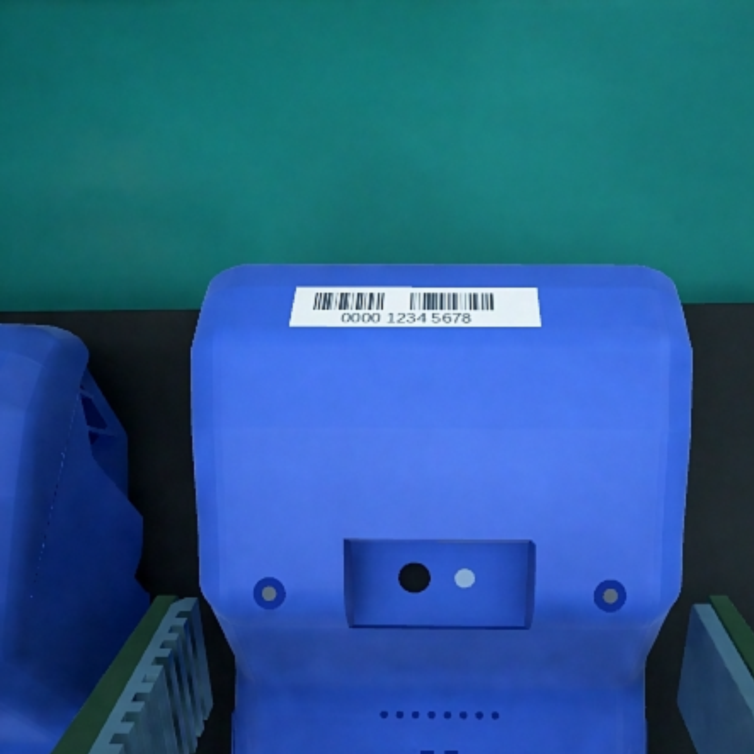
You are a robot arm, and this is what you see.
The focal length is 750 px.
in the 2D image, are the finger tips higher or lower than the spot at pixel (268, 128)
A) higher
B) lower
B
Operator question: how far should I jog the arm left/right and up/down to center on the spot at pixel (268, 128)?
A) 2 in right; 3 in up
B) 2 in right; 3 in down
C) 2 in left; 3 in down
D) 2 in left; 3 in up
D
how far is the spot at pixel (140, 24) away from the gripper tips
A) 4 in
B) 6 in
B
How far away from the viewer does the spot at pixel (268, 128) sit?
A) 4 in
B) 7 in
B
